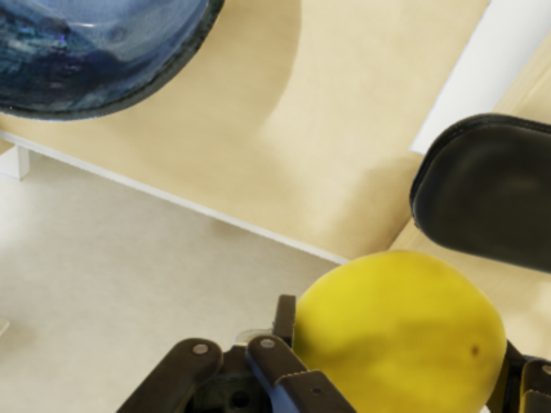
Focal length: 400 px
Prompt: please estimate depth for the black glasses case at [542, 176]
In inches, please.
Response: 5.5 inches

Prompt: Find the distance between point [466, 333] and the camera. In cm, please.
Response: 11.2 centimeters

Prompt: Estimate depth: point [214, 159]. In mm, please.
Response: 244 millimeters

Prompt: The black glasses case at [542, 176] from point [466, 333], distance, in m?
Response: 0.069 meters

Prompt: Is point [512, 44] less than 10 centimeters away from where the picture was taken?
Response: no

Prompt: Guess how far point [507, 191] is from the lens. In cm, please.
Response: 14.6 centimeters

